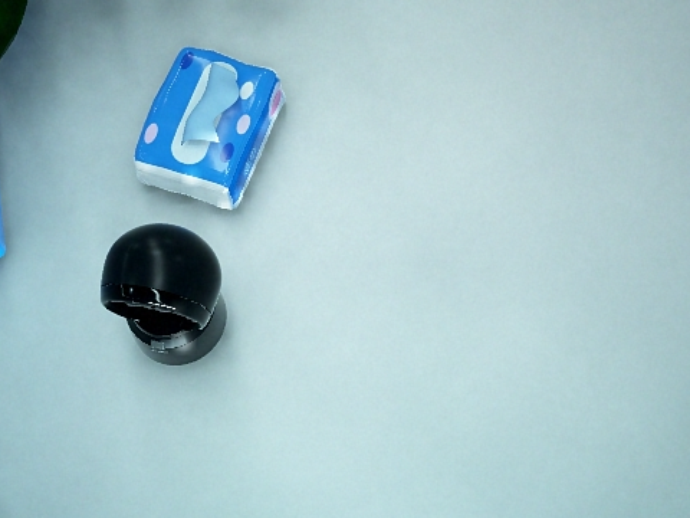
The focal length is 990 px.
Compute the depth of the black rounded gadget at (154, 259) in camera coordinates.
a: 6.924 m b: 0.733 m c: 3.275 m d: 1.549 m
b
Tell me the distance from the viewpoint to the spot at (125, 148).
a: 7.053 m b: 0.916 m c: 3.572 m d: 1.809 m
b
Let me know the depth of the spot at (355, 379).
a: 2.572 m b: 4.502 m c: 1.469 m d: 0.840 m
d
